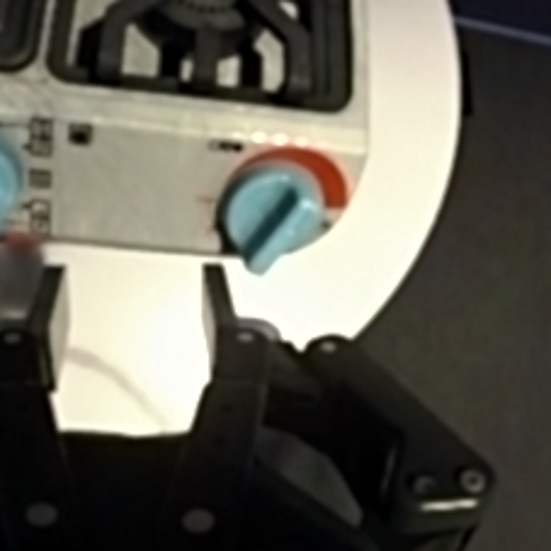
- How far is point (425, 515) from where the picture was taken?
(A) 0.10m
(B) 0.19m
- A
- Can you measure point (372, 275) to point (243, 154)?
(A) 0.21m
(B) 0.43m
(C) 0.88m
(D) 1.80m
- B
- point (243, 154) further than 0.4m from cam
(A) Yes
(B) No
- B
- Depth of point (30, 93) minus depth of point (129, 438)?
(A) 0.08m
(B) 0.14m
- A
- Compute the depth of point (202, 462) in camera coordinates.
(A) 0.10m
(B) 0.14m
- A
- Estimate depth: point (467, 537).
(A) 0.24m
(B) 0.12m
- B
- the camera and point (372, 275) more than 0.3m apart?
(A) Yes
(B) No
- A
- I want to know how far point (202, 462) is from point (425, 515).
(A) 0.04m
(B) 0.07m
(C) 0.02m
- A
